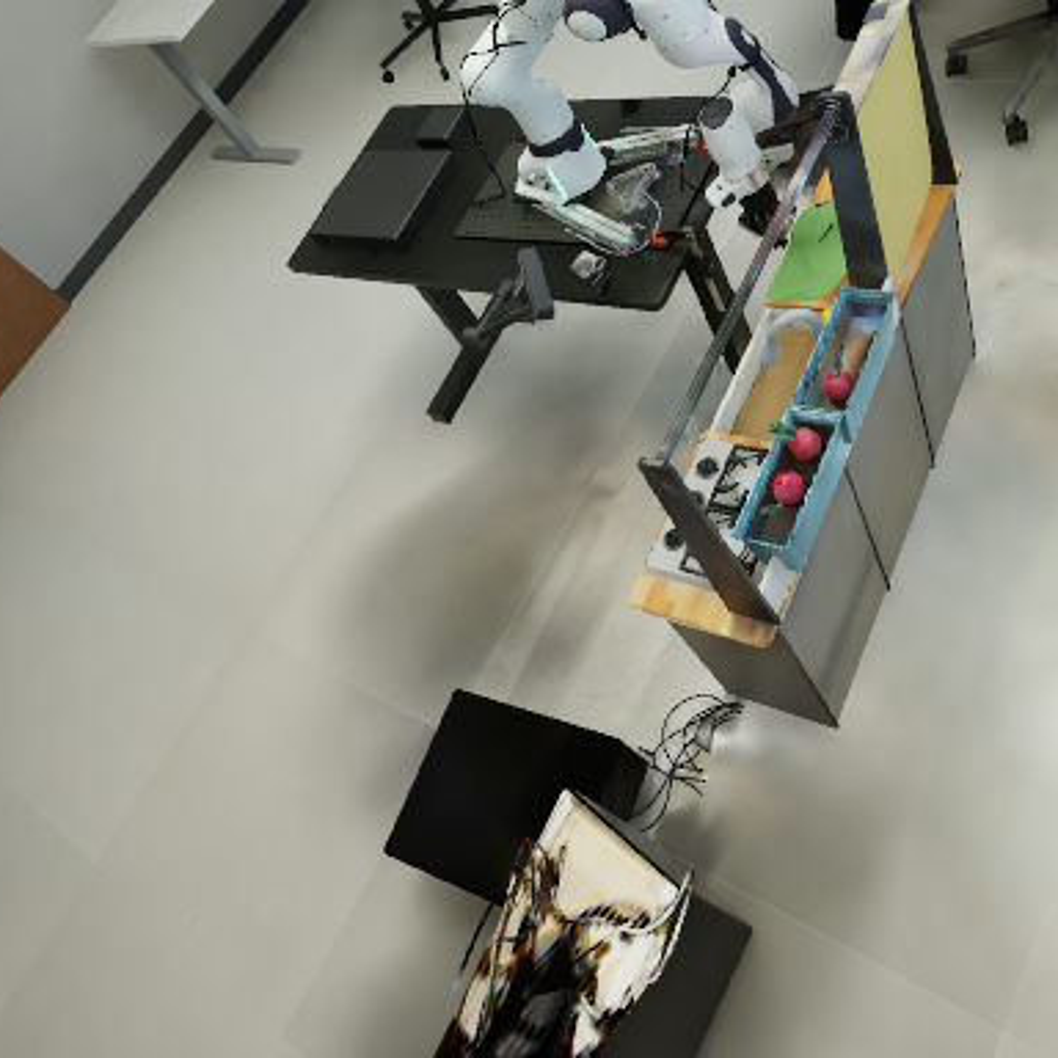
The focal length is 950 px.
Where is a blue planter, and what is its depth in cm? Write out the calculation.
Pixel: (872, 315)
Edge pixels: (826, 412), (877, 289)
Span in pixels = √((877 - 826)² + (412 - 289)²) = 133 px
Real span ≈ 23.9 cm
Distance from the camera = focal length · real span / span in pixels = 950 · 23.9 / 133 = 170.7 cm
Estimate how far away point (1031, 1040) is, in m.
1.681
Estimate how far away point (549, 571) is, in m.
2.625
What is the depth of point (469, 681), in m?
2.556
